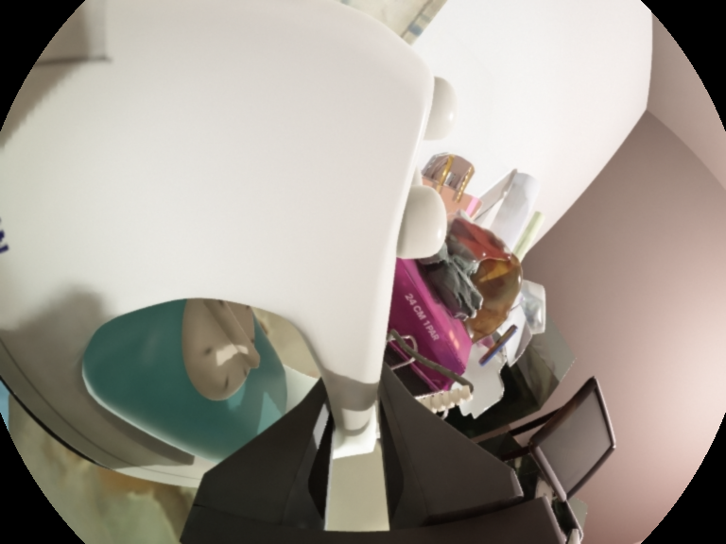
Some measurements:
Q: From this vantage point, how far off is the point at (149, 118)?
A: 22 millimeters.
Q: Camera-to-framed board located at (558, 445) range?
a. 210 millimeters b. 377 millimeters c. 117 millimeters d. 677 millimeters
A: d
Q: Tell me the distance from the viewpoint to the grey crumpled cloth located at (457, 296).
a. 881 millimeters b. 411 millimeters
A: b
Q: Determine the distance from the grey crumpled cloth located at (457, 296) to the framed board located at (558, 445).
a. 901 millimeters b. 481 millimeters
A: a
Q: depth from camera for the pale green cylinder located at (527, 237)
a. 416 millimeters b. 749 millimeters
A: b
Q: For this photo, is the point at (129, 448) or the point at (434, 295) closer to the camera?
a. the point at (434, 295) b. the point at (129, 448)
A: b
